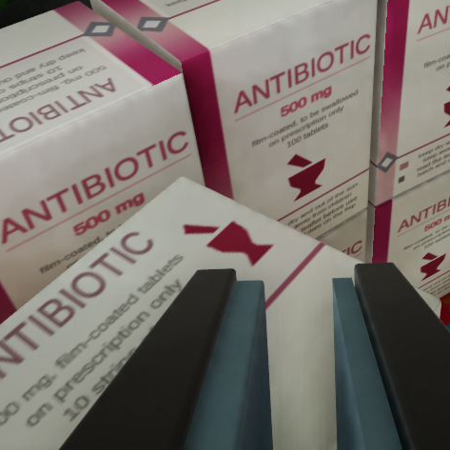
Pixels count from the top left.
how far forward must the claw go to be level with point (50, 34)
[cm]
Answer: 11.6 cm
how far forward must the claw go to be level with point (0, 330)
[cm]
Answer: 3.2 cm
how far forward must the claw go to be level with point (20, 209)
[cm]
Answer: 7.9 cm
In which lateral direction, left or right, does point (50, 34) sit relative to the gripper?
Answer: left
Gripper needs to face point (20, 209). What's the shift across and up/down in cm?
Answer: left 6.4 cm, up 0.5 cm
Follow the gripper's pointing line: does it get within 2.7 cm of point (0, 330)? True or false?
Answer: false
